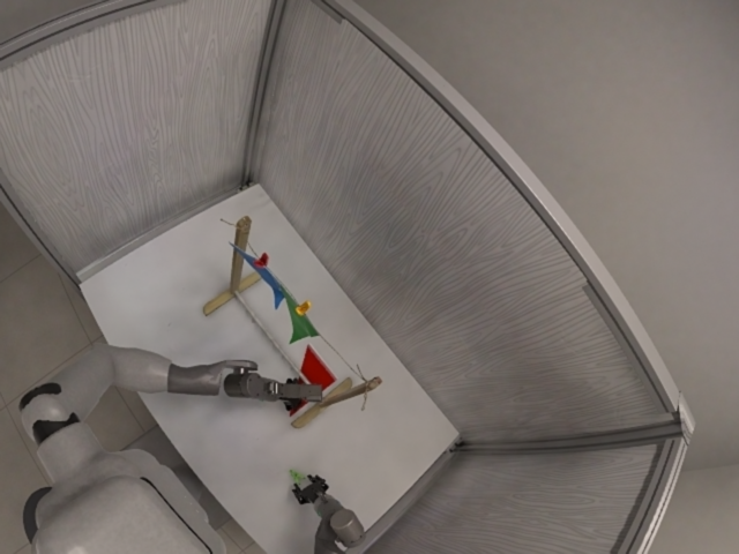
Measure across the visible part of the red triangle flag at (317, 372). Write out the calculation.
True size ≈ 11.3 cm
Opposite edges: (304, 356), (328, 386)
Size in the image = √((328 − 304)² + (386 − 356)²) = 38 px
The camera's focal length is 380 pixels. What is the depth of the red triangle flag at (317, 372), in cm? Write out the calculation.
Distance from the camera = focal length × true size ÷ size in the image = 380 × 11.3 ÷ 38 = 113.0 cm
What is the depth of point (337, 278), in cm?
120.9
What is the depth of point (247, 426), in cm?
95.4
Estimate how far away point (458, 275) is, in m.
0.780
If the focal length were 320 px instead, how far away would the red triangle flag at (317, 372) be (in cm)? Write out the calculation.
Distance from the camera = focal length × true size ÷ size in the image = 320 × 11.3 ÷ 38 = 95.2 cm
